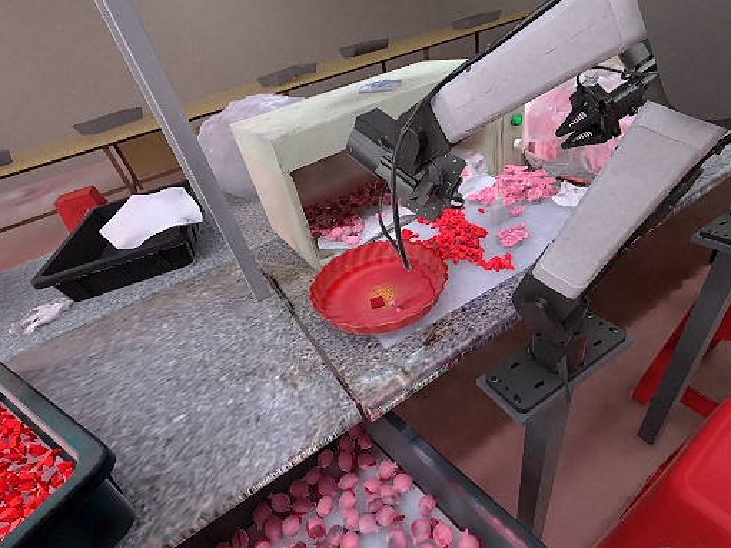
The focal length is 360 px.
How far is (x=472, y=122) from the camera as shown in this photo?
359 mm

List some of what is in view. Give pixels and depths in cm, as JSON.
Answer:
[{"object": "red scalloped tray", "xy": [384, 269], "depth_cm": 74.1}]

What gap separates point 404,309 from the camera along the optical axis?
2.078 ft

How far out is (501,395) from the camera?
45.7 centimetres

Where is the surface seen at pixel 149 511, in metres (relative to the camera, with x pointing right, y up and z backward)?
(-0.265, -0.293, -0.444)

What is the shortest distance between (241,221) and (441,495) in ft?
2.997

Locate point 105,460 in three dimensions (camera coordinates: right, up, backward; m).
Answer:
(-0.264, -0.189, -0.368)

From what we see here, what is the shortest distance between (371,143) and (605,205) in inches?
11.00

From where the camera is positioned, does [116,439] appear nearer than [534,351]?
No

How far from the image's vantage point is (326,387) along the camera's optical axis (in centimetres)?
54.1

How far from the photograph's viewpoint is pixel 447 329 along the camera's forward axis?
58.3 centimetres

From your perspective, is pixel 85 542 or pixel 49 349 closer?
pixel 85 542

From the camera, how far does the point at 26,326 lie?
83.7 centimetres

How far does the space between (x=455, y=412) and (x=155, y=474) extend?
0.984 m

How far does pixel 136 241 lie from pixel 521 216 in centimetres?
91.5

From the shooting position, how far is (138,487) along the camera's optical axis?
0.474 m

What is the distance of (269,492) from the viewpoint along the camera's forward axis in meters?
0.644

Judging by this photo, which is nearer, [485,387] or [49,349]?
[485,387]
